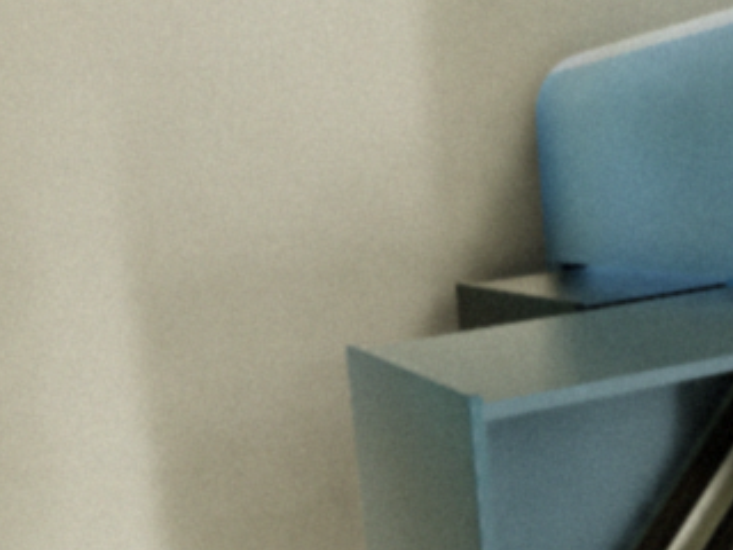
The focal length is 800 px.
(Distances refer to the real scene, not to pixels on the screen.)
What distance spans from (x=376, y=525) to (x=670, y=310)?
58 millimetres

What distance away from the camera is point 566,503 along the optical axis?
5.57 inches

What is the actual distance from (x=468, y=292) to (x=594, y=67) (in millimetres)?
55

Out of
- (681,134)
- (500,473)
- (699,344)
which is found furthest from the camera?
(681,134)

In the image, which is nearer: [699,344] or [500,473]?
[699,344]

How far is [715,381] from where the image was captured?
5.97 inches

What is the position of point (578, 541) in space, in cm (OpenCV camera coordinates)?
(3.6, 4.6, 14.3)

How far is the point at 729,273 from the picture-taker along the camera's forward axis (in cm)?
15.1

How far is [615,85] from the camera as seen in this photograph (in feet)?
0.561

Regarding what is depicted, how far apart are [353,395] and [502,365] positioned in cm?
2.7

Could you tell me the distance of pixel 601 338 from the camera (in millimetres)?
121

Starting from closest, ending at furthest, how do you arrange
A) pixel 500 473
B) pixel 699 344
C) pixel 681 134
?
1. pixel 699 344
2. pixel 500 473
3. pixel 681 134

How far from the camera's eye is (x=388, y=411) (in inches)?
4.46

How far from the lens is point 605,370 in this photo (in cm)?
10.3

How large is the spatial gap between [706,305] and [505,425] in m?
0.037

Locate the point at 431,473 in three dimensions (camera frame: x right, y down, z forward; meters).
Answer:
(0.008, 0.025, 0.103)

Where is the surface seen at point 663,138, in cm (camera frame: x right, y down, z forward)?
(5.5, -2.6, 16.0)

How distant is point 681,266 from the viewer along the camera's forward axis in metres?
0.161

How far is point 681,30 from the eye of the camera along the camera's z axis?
16.1cm

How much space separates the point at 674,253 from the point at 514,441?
0.053 m

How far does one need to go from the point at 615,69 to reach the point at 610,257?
3.9 centimetres

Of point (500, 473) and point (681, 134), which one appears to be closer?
point (500, 473)
